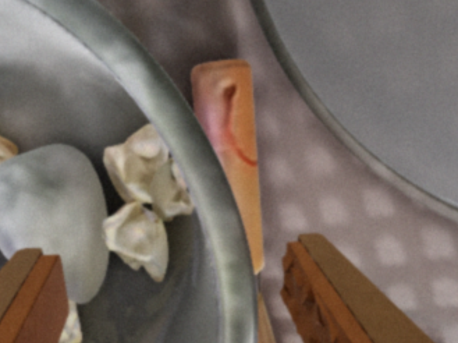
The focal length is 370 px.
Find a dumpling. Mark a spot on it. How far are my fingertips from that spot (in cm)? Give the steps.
Where the fingertips would meet: at (173, 276), depth ≈ 6.5 cm
Dumpling: at (149, 246), depth ≈ 19.0 cm
Ahead = object depth − fingertip depth = 19.0 − 6.5 = 12.5 cm
Right of the fingertips ≈ -1.5 cm
Down from the fingertips ≈ 1.6 cm
Straight-line distance = √(ahead² + right² + down²) = √(12.5² + (-1.5)² + 1.6²) = 12.7 cm
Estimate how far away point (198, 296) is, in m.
0.18
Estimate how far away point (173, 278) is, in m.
0.21
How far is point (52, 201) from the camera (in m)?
0.18
